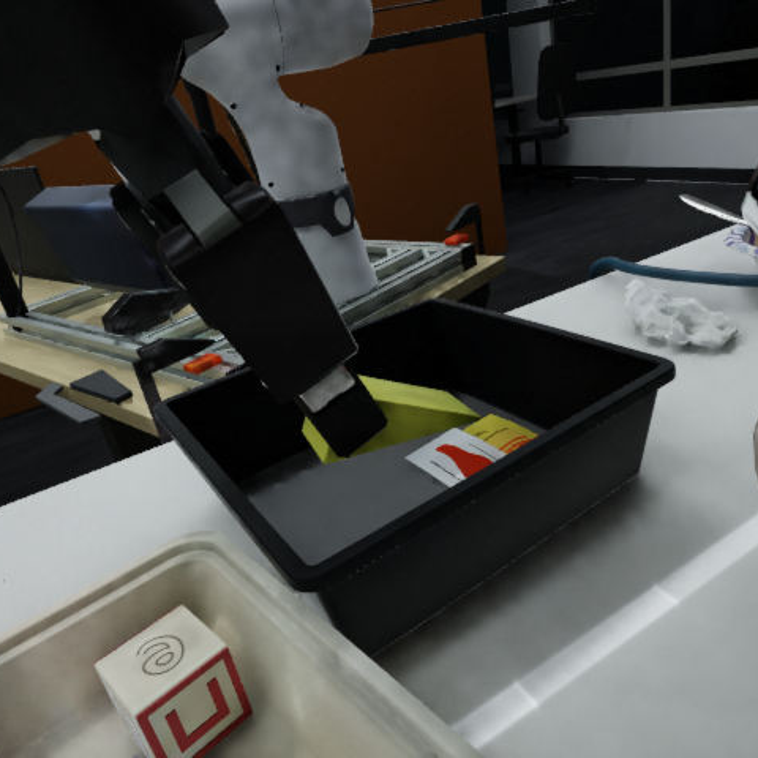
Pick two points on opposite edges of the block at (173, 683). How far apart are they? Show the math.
True size ~ 4.1 cm
Edges: (138, 632), (216, 744)
Size in the image = sqrt((216 - 138)**2 + (744 - 632)**2) = 136 px
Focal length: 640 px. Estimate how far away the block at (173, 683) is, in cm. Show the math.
Distance from the camera = focal length * true size / size in the image = 640 * 4.1 / 136 = 19.3 cm
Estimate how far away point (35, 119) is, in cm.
14.2
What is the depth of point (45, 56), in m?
0.136
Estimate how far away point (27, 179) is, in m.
1.255
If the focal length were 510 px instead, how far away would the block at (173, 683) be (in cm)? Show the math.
Distance from the camera = focal length * true size / size in the image = 510 * 4.1 / 136 = 15.4 cm
